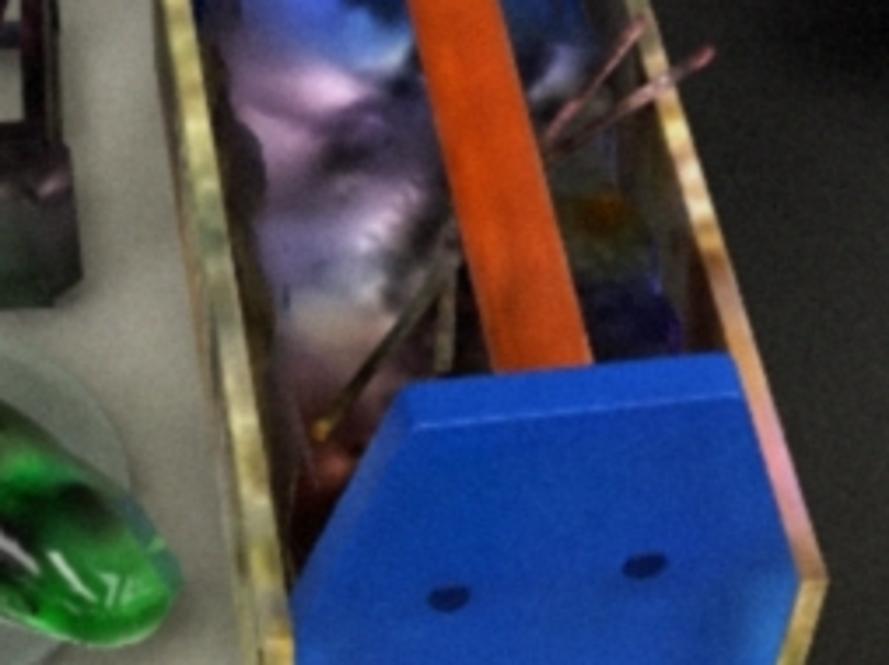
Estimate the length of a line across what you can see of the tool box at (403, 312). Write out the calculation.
Physical size ≈ 12.0 cm
Edges: (196, 343), (731, 264)
Size in the image = √((731 − 196)² + (343 − 264)²) = 541 px
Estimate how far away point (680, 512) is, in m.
0.489
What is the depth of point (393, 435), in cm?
46.4
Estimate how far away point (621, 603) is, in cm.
51.2
